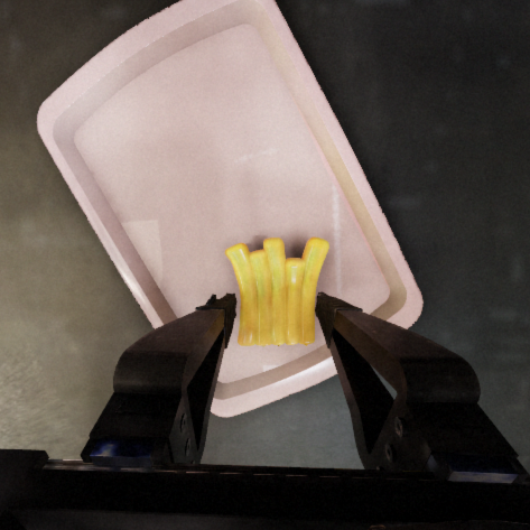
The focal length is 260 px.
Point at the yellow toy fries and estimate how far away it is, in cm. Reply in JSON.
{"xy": [265, 272], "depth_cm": 14.0}
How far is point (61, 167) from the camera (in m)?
0.148
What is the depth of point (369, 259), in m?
0.159
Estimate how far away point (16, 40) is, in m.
0.153
